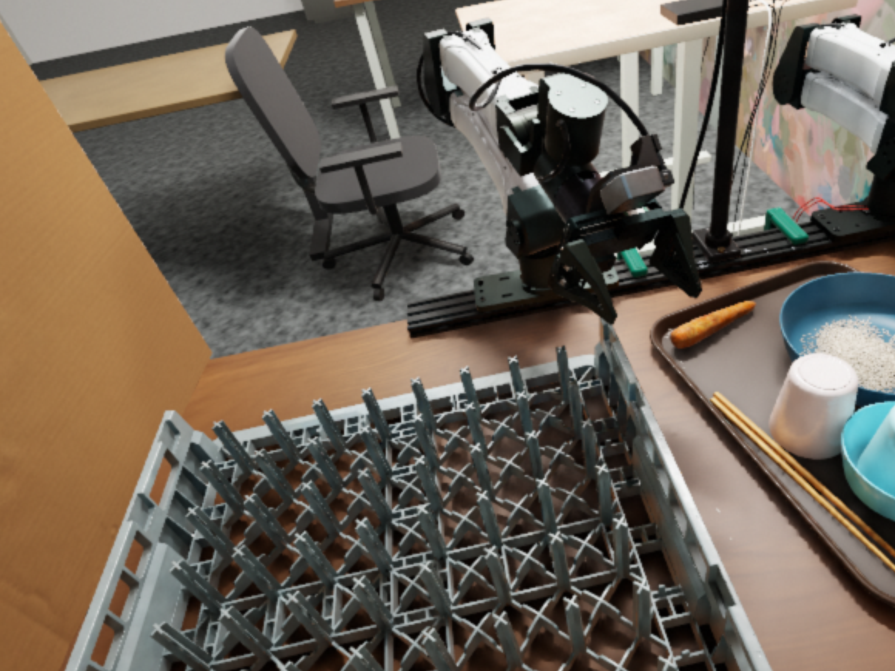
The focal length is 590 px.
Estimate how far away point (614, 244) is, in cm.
57.7
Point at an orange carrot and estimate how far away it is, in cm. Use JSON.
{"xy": [685, 332], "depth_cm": 71.0}
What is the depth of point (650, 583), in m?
0.523
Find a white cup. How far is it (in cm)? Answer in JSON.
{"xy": [815, 431], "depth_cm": 56.7}
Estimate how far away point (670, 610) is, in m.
0.491
